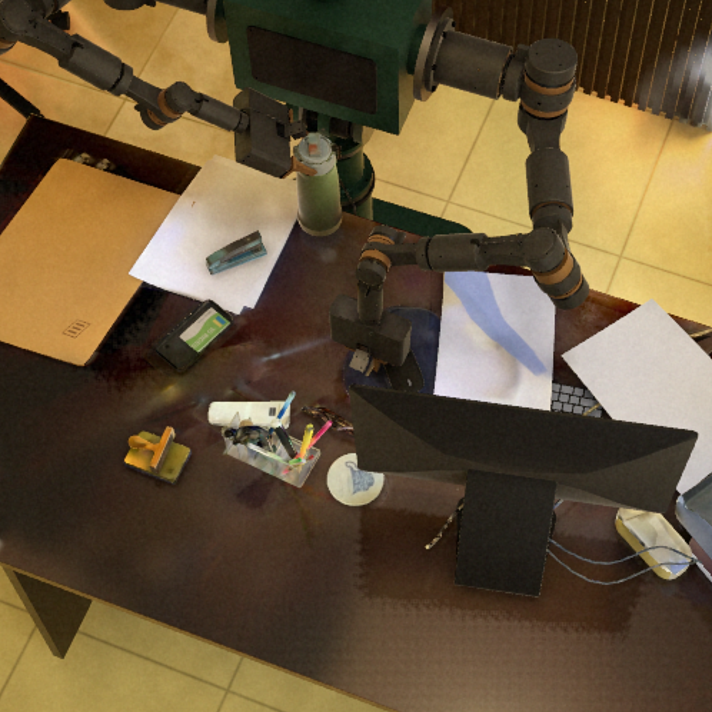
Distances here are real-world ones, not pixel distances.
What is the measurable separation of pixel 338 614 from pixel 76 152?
1.097 m

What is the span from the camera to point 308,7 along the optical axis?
2731 millimetres

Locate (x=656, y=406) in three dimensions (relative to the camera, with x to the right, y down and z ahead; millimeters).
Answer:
(535, 90, 2884)

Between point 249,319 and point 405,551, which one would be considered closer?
point 405,551

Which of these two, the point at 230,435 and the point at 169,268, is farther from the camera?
the point at 169,268

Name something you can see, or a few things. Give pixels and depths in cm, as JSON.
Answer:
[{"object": "teal stapler", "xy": [253, 245], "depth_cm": 304.9}, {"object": "black container", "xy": [183, 355], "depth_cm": 298.2}, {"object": "tan envelope", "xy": [79, 285], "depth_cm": 305.2}, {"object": "black desktop monitor", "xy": [513, 535], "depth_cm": 264.0}, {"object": "green water bottle", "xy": [315, 189], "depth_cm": 294.2}]

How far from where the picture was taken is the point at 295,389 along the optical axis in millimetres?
2945

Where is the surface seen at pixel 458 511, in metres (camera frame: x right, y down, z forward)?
(0.175, 0.266, 2.786)

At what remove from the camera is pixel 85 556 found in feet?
9.178

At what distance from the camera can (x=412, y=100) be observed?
9.558 ft

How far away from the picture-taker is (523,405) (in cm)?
290.4

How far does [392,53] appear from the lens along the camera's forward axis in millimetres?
2700

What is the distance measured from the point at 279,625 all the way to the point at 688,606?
688mm

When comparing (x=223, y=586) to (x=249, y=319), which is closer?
(x=223, y=586)

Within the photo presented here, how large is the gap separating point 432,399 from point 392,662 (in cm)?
52.0

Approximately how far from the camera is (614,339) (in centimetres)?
295.1

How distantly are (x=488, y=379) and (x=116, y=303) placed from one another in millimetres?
707

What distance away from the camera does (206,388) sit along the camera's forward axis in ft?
9.681
